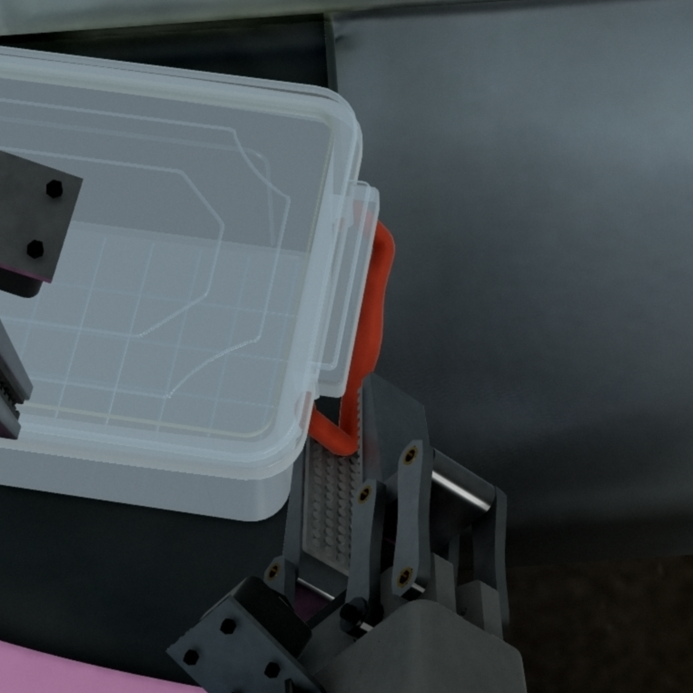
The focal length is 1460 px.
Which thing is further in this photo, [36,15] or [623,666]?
[623,666]

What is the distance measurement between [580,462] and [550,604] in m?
0.265

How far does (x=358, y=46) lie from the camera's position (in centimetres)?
67.0

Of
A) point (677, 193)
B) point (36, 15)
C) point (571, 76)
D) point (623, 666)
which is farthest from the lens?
point (623, 666)

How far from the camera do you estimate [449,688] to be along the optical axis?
0.350 m

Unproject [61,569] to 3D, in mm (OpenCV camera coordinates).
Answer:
(-102, 80, 527)

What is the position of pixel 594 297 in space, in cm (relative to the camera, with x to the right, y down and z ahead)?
(15.4, -3.0, 90.4)

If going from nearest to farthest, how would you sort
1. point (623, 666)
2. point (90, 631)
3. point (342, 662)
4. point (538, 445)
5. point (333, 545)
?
point (342, 662), point (333, 545), point (90, 631), point (538, 445), point (623, 666)

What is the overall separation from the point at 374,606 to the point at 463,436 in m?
0.702

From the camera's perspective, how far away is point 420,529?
15.47 inches

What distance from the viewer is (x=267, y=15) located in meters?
0.624

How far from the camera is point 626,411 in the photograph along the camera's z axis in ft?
3.504

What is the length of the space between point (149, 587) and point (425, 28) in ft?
0.945

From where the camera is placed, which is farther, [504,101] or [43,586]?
[504,101]

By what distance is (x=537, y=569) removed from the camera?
54.62 inches

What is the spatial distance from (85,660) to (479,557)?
0.552 ft

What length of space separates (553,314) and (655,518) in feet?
1.403

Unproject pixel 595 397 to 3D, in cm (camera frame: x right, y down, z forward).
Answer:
(17.8, 3.6, 104.1)

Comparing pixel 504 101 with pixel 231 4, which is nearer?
pixel 231 4

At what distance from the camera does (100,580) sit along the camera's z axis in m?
0.524

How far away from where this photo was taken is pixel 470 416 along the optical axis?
105.8cm

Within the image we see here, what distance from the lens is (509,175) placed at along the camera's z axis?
0.774 m

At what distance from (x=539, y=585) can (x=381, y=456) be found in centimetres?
97.4
